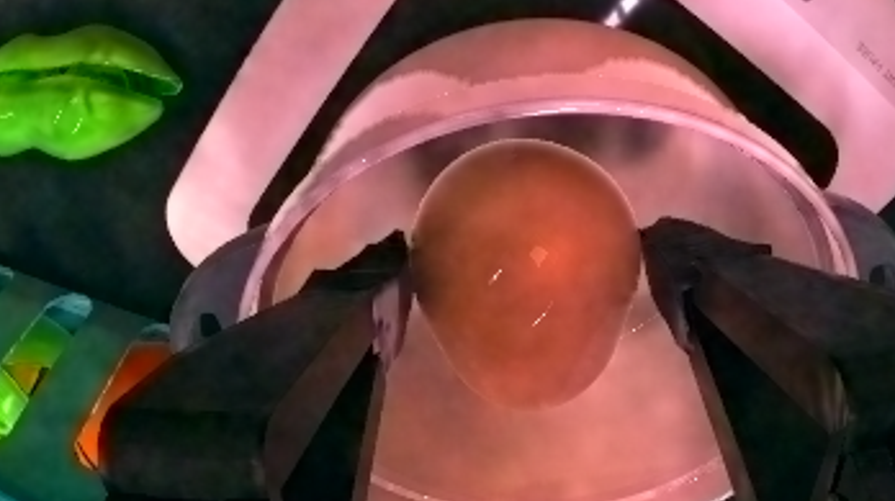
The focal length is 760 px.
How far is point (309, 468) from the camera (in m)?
0.11
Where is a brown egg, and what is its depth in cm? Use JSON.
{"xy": [510, 214], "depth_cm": 12.6}
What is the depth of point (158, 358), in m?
0.22
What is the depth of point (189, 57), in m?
0.20
